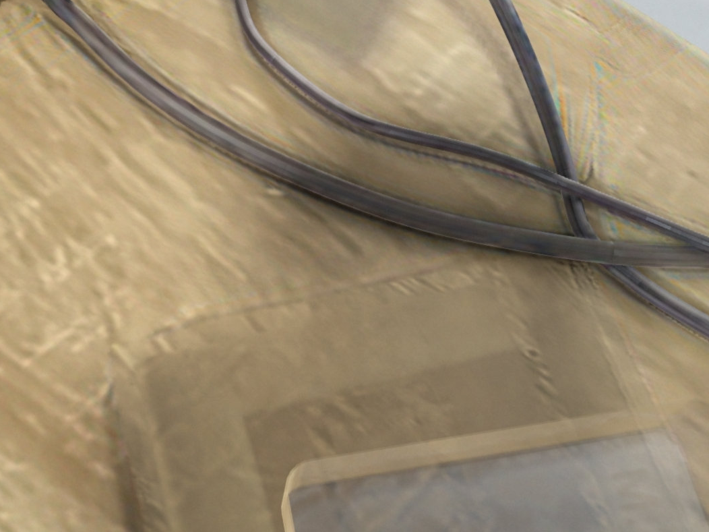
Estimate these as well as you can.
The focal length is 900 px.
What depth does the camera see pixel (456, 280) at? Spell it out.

Two hundred fourteen millimetres

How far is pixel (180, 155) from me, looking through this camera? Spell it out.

Two hundred eighteen millimetres

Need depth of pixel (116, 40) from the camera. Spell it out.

Two hundred thirty-two millimetres

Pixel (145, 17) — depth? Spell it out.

Two hundred thirty-seven millimetres

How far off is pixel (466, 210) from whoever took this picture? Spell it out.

Two hundred twenty-four millimetres

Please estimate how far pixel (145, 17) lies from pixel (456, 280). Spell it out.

One hundred seven millimetres

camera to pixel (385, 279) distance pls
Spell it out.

Two hundred eleven millimetres

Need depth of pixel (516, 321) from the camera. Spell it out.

Two hundred eleven millimetres

